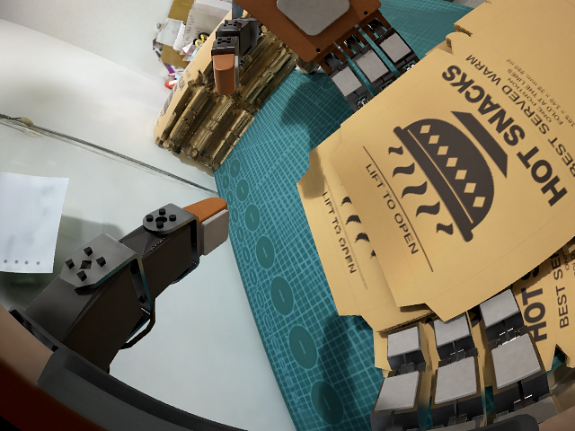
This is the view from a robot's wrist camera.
The real-world distance between the point at (455, 288) and the point at (460, 83) is approximately 170mm.
Comparing how far the point at (190, 265) and the point at (145, 268) are from the camera, the nearer is the point at (145, 268).
From the camera's viewpoint, the farther of the point at (460, 83) and the point at (231, 198) is the point at (231, 198).
The distance from the camera to the point at (196, 148) comes out to 541mm.
Between the point at (141, 316) and the point at (455, 288), the one lying at greater depth is the point at (455, 288).
The actual distance between the point at (141, 316) and the point at (231, 198) is close to 422mm.
Straight-line distance, the point at (196, 148) to the point at (190, 265): 470mm.
